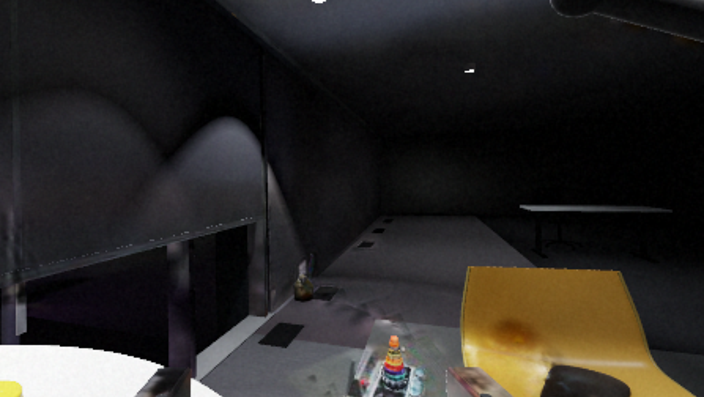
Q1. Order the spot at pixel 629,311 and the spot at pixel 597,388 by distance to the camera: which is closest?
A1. The spot at pixel 597,388.

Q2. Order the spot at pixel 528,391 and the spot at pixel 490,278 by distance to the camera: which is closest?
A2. The spot at pixel 528,391.

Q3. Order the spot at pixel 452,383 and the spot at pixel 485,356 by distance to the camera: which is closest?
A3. The spot at pixel 452,383.

